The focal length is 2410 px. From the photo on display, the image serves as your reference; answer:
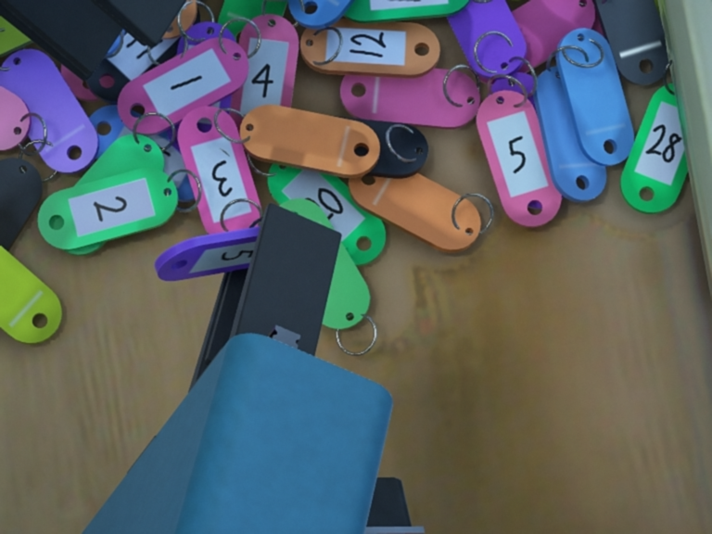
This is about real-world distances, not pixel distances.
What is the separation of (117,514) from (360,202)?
207 millimetres

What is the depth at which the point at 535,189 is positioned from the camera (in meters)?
0.838

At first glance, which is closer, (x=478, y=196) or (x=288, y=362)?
(x=288, y=362)

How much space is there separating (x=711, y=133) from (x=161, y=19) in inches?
8.95

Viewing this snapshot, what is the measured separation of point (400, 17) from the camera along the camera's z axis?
85.0 centimetres

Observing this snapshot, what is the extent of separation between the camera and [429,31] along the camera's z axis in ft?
2.801

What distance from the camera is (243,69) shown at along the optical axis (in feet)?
2.766

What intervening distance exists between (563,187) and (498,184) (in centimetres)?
2.3

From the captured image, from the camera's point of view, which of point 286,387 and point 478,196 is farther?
point 478,196

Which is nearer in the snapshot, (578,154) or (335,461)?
(335,461)

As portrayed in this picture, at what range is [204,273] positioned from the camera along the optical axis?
2.338ft

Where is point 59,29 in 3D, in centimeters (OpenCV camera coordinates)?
(-8.9, -7.1, 72.1)

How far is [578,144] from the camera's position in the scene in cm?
84.2

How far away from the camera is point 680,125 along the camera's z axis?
2.776 feet

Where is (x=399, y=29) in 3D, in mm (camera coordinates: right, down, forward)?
(15, -84, 854)

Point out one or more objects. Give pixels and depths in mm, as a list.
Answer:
- orange key tag (292, 129): 839 mm
- purple key tag (234, 258): 711 mm
- green key tag (94, 213): 833 mm

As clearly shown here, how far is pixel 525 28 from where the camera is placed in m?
0.851

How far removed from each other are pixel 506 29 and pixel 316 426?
282 millimetres
